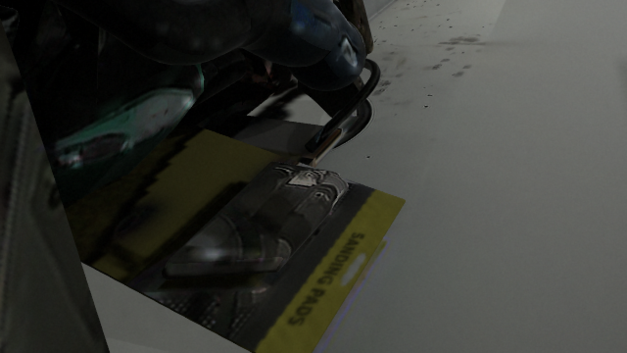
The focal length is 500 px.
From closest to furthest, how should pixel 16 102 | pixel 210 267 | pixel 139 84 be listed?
1. pixel 16 102
2. pixel 210 267
3. pixel 139 84

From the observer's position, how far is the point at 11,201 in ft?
0.457

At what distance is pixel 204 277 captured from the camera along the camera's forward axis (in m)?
0.272

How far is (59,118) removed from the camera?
27.9 cm

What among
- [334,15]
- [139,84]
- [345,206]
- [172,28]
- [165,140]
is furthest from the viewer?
[165,140]

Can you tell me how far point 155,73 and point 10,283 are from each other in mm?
164

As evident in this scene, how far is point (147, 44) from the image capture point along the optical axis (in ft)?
0.763

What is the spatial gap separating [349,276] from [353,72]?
176 mm

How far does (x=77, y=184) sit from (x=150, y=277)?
0.247ft

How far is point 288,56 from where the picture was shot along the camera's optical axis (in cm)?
33.8

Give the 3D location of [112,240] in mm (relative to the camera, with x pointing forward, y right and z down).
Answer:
(303, -121, 39)

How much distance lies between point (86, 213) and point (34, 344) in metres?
0.182

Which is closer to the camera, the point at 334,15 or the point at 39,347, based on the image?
the point at 39,347

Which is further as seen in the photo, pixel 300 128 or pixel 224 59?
pixel 300 128

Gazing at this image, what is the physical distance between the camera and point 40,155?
0.475 feet

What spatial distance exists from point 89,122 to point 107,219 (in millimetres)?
66

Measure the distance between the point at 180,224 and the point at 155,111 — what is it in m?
0.072

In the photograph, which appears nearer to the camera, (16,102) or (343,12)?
(16,102)

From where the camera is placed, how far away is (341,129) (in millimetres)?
421

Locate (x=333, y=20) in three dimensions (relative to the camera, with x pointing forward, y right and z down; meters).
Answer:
(0.355, 0.014, -0.110)

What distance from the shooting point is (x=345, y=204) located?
0.336m

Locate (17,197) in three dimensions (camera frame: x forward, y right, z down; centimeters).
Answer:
(14.1, -8.3, 0.6)

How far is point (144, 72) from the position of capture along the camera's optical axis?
27.4 centimetres
